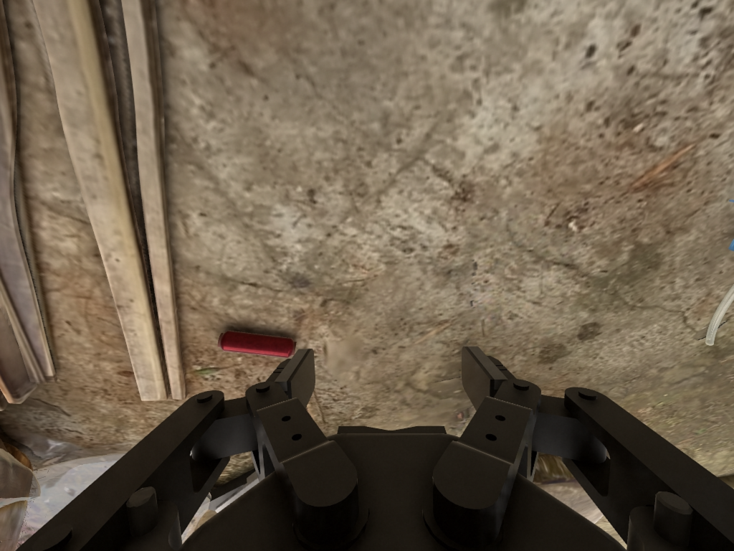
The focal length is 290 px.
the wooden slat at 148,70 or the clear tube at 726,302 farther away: the clear tube
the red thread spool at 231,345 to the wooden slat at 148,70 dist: 167 millimetres
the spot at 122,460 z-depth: 73 millimetres
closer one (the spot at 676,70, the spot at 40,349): the spot at 676,70
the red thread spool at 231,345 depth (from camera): 214 millimetres
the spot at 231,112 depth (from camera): 145 millimetres
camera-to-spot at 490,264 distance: 211 millimetres
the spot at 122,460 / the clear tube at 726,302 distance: 410 millimetres
